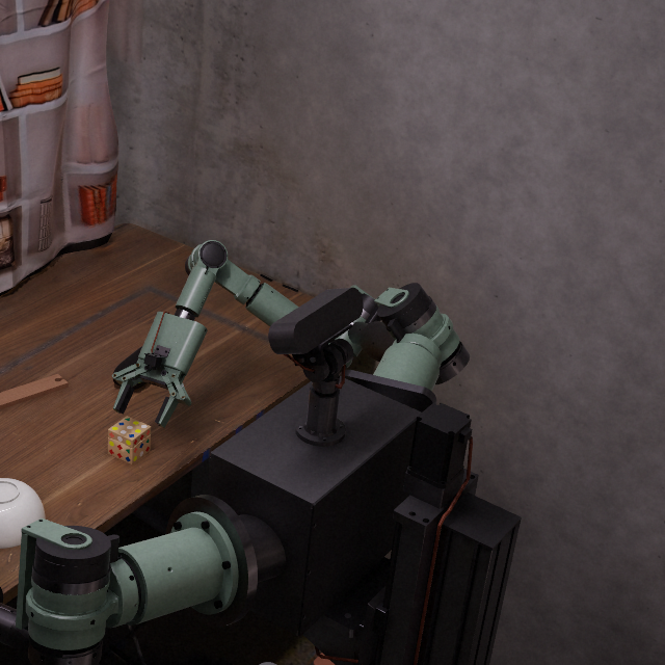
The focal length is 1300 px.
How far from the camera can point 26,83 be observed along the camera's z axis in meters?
2.668

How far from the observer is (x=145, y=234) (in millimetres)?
3173

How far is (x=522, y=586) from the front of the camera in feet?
9.640

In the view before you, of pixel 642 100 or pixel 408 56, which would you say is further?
pixel 408 56

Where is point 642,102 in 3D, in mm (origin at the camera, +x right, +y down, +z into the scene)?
(565, -419, 2368)

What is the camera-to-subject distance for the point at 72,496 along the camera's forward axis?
227.7cm

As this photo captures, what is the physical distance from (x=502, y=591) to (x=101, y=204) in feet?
5.314

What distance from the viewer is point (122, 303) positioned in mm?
2871

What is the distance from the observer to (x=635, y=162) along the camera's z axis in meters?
2.418

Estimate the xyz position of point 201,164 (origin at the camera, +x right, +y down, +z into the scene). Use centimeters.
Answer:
(-30.7, -39.1, 303.3)

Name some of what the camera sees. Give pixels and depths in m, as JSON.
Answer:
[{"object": "wooden puzzle cube", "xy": [125, 447], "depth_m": 2.359}]

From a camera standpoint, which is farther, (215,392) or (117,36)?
(117,36)

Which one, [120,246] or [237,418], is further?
[120,246]

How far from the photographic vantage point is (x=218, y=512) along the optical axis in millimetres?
1614

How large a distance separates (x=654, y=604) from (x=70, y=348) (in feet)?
4.392

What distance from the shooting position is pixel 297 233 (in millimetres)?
2942

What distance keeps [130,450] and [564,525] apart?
1000 mm

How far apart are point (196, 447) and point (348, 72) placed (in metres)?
0.854
